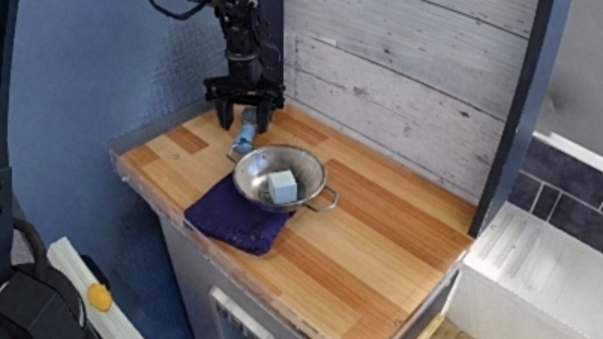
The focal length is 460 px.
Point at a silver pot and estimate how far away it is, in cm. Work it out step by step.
Position in the image: (249, 182)
Opposite edges: (232, 174), (325, 182)
Span in pixels = √((325 − 232)² + (182 − 174)²) = 93 px
Real span ≈ 9.6 cm
Distance from the camera = focal length × real span / span in pixels = 460 × 9.6 / 93 = 47.5 cm
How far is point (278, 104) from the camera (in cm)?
54.5
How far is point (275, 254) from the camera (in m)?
0.443
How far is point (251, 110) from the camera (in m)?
0.619
